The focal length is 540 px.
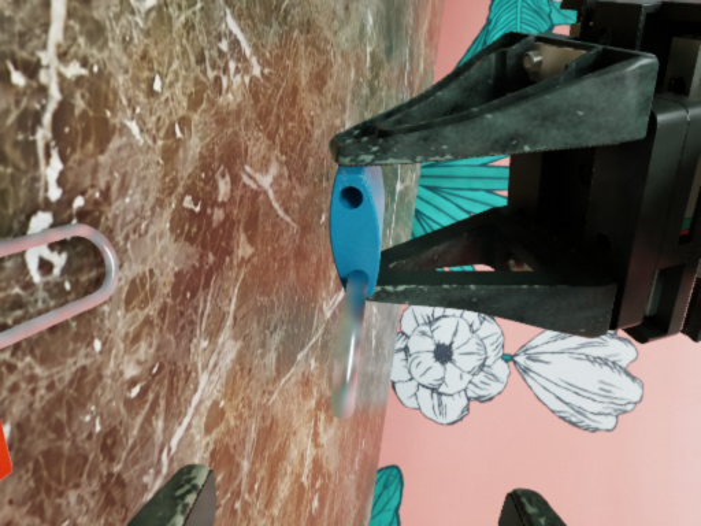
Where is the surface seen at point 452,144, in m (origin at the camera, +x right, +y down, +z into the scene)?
(0.026, -0.030, 0.137)

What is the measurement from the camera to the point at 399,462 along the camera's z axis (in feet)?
1.938

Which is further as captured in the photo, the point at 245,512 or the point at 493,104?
the point at 245,512

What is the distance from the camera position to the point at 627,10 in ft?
0.469

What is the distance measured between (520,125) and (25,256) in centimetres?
14.5

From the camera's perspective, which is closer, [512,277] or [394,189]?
[512,277]

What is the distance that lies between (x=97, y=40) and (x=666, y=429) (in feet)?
1.902

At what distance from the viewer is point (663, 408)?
0.535 metres

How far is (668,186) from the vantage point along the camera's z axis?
0.142 m

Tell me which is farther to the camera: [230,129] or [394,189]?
[394,189]

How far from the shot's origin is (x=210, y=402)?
0.256m

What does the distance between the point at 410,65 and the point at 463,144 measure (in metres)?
0.460

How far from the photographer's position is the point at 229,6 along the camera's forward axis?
248mm

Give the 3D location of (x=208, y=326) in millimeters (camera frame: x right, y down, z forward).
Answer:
(-66, 30, 250)

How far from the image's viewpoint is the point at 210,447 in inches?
10.17

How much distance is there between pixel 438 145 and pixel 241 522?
245 mm

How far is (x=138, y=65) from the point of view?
0.646 ft
